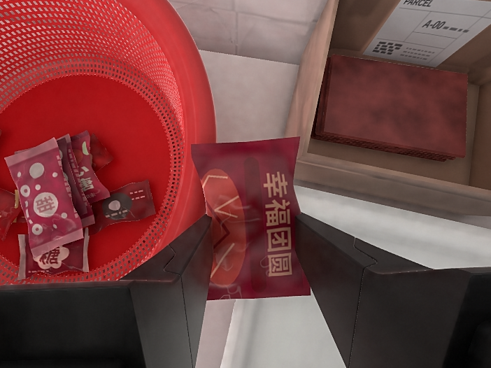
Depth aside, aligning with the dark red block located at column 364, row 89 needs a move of 13.3 centimeters right and 7.1 centimeters up.
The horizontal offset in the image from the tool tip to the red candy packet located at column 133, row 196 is 10.8 centimeters left.
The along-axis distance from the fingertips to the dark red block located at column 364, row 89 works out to 14.7 centimeters.
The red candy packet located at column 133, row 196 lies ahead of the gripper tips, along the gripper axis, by 11.7 centimeters.
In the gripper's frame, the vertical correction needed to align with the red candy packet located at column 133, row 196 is 3.8 centimeters down.
